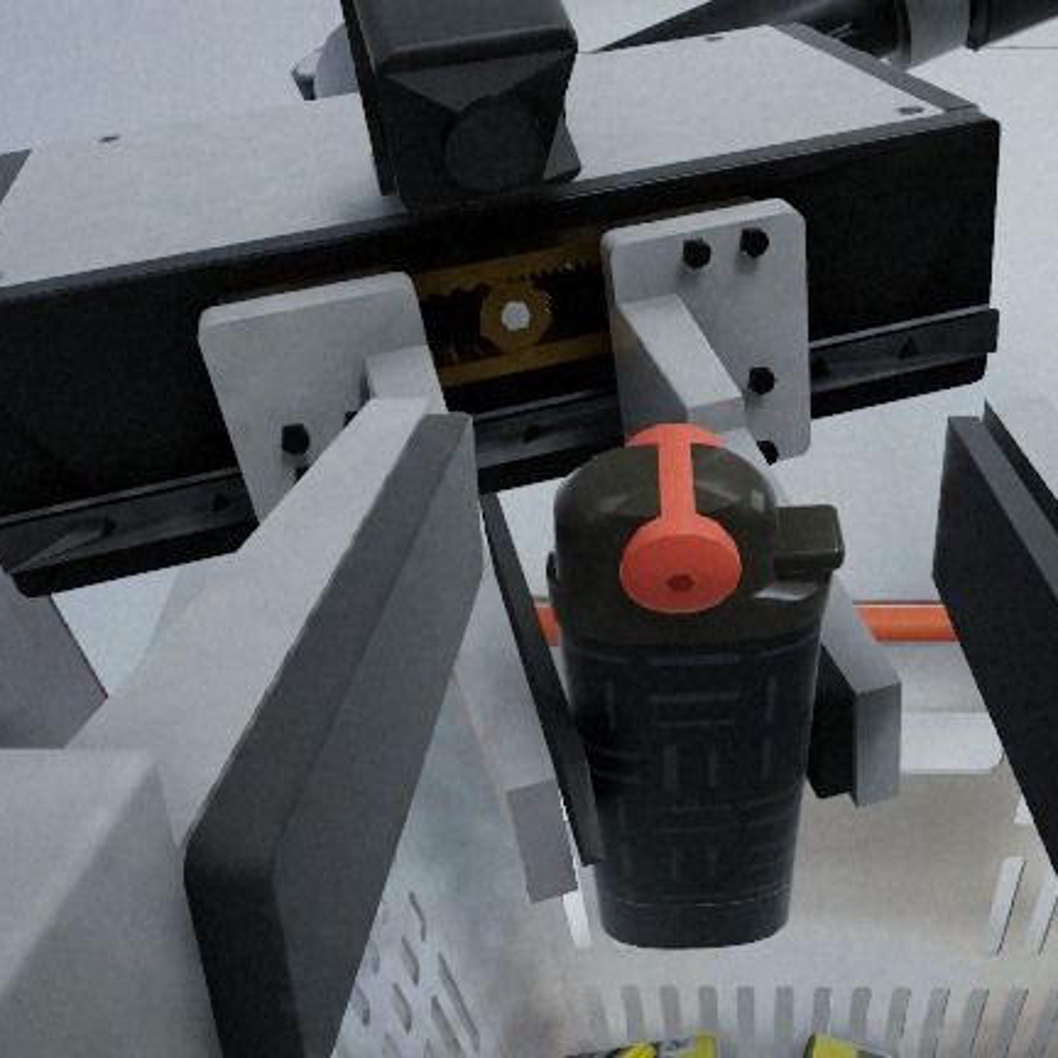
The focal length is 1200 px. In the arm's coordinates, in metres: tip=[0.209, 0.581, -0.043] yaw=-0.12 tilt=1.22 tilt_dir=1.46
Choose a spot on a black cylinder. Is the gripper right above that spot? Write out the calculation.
Black cylinder: at (696, 829)
Where the gripper would land: (705, 547)
Error right in the image ≈ -0.001 m
Error up in the image ≈ -0.004 m
Image right, in the arm's axes = (cos(yaw), sin(yaw)) = (cos(-0.12), sin(-0.12)) = (0.993, -0.120)
Image up, in the arm's axes = (-sin(yaw), cos(yaw)) = (0.120, 0.993)
Move = error right × image right + error up × image up = -0.001 × (0.993, -0.120) + (-0.004) × (0.120, 0.993) = (-0.001, -0.004) m
New position = tip + move = (0.209, 0.581) + (-0.001, -0.004) = (0.208, 0.577) m
Distance to move = √((-0.001)² + (-0.004)²) = 0.004 m
Lined up (within 0.02 m)? 0.004 < 0.02, so yes
